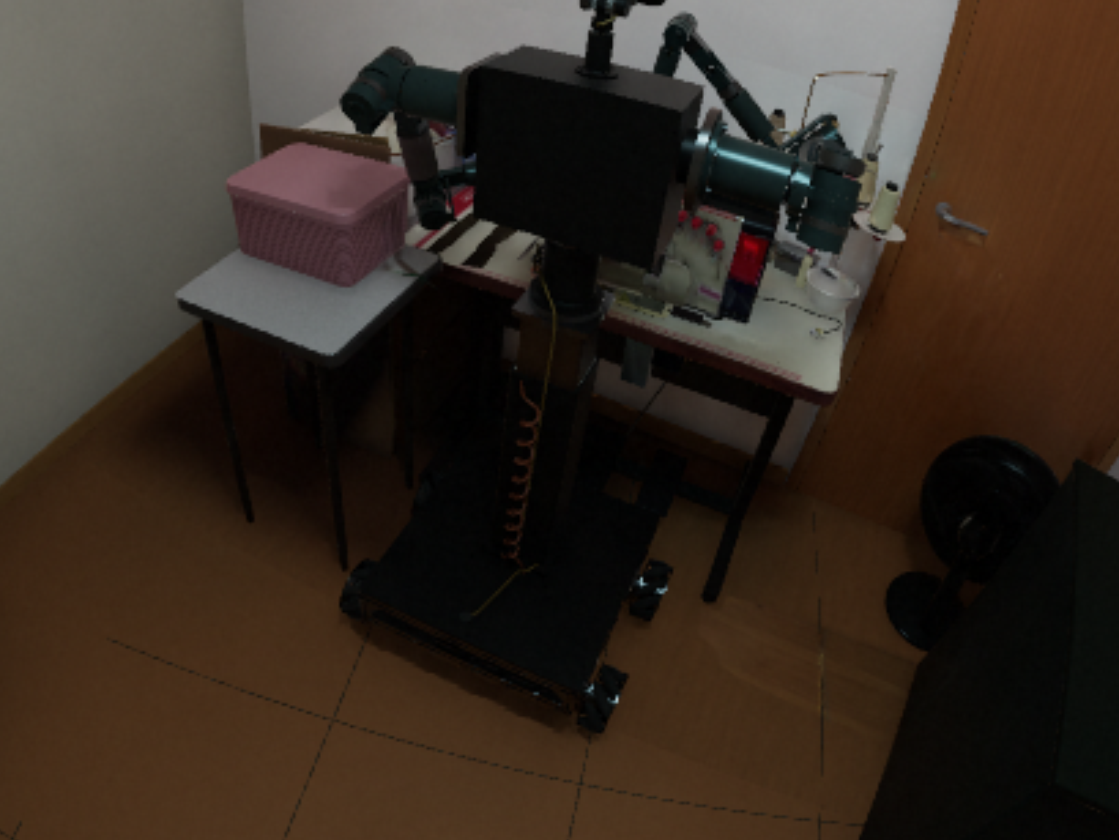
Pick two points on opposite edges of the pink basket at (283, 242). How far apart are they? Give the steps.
Actual size: about 39.2 cm
Edges: (238, 243), (404, 235)
Apparent size = sqrt((404 - 238)^2 + (243 - 235)^2) = 166 px
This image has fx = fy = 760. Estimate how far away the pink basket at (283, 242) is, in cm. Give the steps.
Depth = focal length * actual size / apparent size = 760 * 39.2 / 166 = 179.5 cm
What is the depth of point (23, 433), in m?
2.11
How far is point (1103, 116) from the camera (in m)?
1.23
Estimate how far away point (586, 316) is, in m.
1.31
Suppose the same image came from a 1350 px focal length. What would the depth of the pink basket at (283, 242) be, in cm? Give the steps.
Depth = focal length * actual size / apparent size = 1350 * 39.2 / 166 = 318.8 cm
